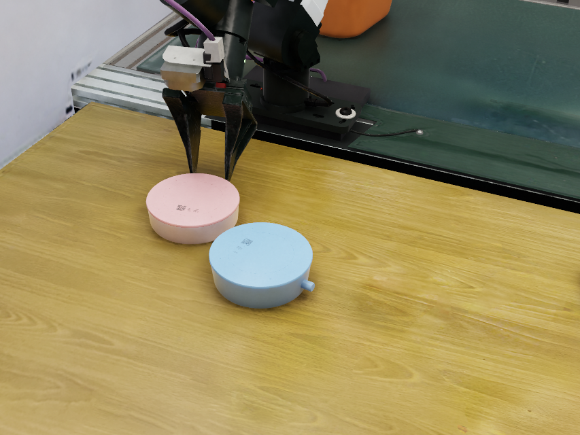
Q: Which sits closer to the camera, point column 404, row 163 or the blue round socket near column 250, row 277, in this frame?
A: The blue round socket near column 250, row 277
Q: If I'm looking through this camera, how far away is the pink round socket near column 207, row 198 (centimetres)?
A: 90.5 cm
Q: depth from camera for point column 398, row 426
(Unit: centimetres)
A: 68.6 cm
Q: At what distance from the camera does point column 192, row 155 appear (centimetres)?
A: 94.2 cm
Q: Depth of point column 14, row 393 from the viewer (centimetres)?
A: 70.8 cm
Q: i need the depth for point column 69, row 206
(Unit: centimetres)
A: 93.7 cm
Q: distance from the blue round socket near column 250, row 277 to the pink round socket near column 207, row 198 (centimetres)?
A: 15.2 cm
